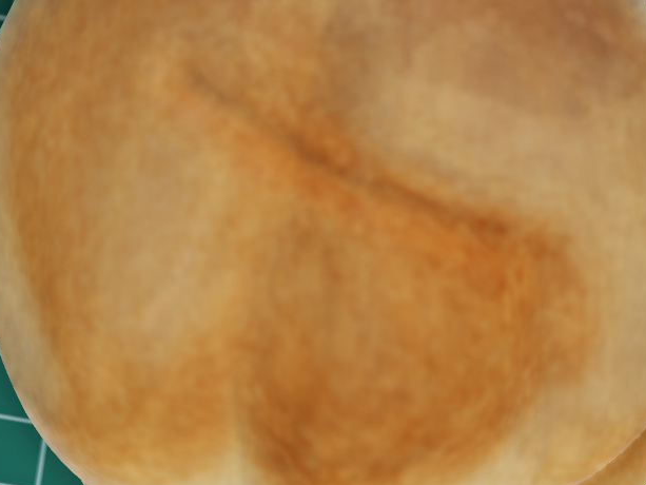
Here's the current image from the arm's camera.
Estimate the distance from the camera to the round bun located at (398, 123). (Unit: mm) 99
What is the distance between the camera and pixel (459, 286)? (Unit: mm) 100
Depth of pixel (508, 84) from the viewer? (Unit: mm) 101
Checking: how far is pixel (38, 218) from my camera right now? (Unit: mm) 106
What's the camera depth reading for pixel (635, 209)? (Unit: mm) 106
Pixel (269, 313) — depth? (Unit: mm) 104
